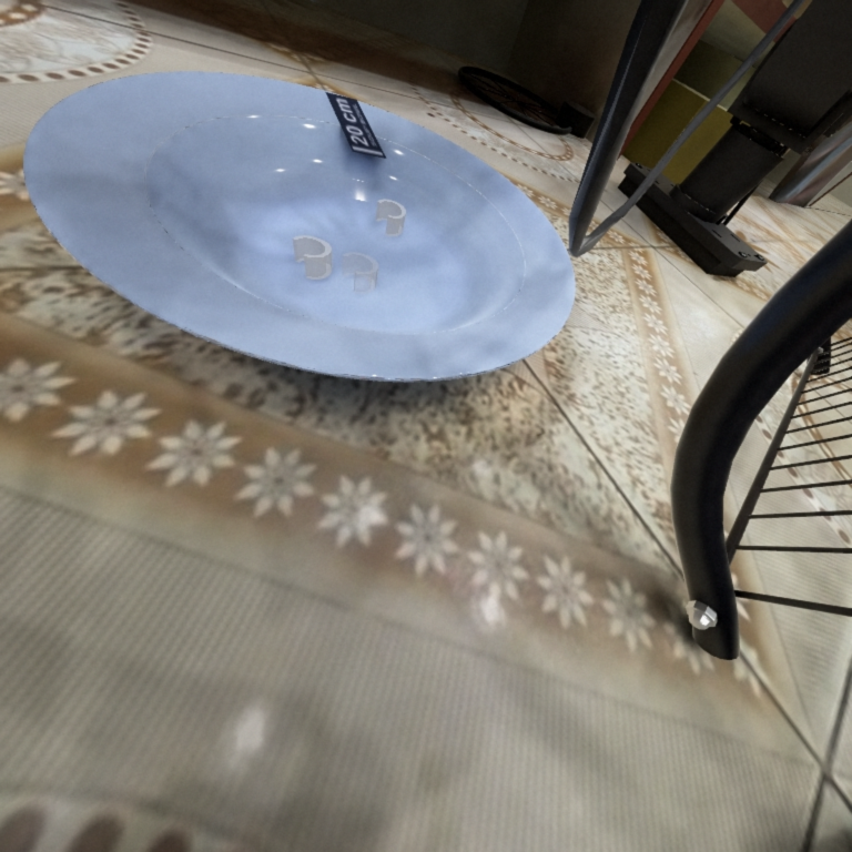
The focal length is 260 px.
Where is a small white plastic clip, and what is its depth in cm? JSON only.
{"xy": [317, 265], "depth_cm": 11.7}
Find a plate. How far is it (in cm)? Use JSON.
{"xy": [164, 222], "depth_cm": 8.3}
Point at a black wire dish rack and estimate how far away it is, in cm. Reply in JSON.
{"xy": [697, 501], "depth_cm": 7.7}
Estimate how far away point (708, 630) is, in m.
0.090
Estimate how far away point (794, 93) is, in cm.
22.2
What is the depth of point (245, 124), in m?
0.124
